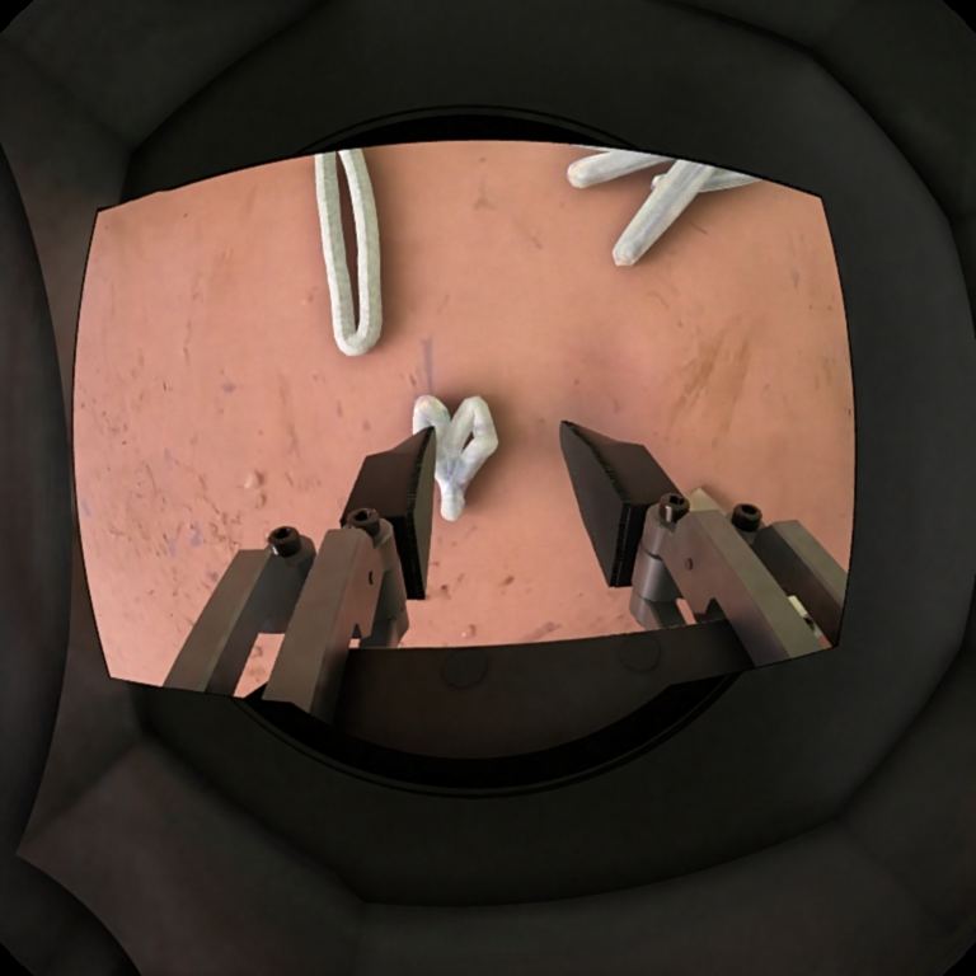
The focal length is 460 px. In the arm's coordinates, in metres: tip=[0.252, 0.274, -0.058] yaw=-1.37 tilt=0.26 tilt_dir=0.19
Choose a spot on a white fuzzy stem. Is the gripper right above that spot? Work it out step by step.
White fuzzy stem: at (677, 182)
Going straight down, the gripper lands at: (494, 425)
Error right in the picture ≈ 0.066 m
Error up in the picture ≈ 0.088 m
Picture right, in the arm's axes = (cos(yaw), sin(yaw)) = (cos(-1.37), sin(-1.37)) = (0.199, -0.980)
Picture up, in the arm's axes = (-sin(yaw), cos(yaw)) = (0.980, 0.199)
Move = error right × picture right + error up × picture up = 0.066 × (0.199, -0.980) + 0.088 × (0.980, 0.199) = (0.099, -0.047) m
Goal = tip + move = (0.252, 0.274) + (0.099, -0.047) = (0.351, 0.227) m
Length of the move = √(0.099² + (-0.047)²) = 0.110 m
Lined up (within 0.02 m)? 0.110 ≥ 0.02, so no
